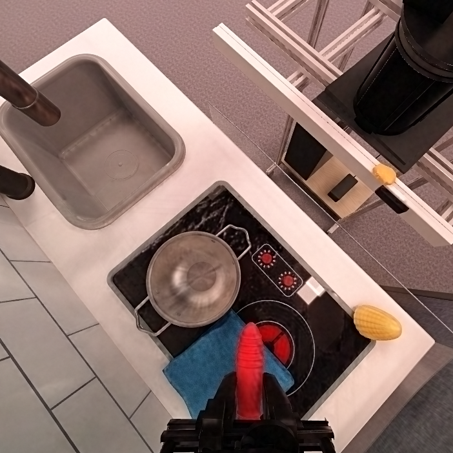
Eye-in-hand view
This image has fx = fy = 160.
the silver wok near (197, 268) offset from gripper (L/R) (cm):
6.3 to the left
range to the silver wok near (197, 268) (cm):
19.6
